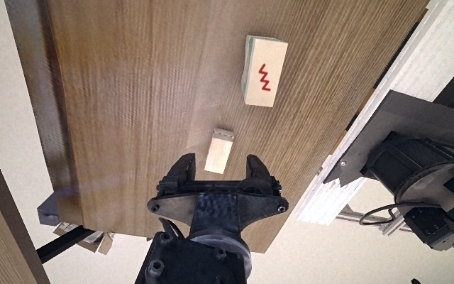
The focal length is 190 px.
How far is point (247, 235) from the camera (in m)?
0.433
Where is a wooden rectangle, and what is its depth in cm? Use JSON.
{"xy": [262, 57], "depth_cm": 17.6}
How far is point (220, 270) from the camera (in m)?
0.076
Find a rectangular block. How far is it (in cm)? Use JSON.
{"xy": [220, 147], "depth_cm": 27.7}
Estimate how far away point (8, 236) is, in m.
0.217
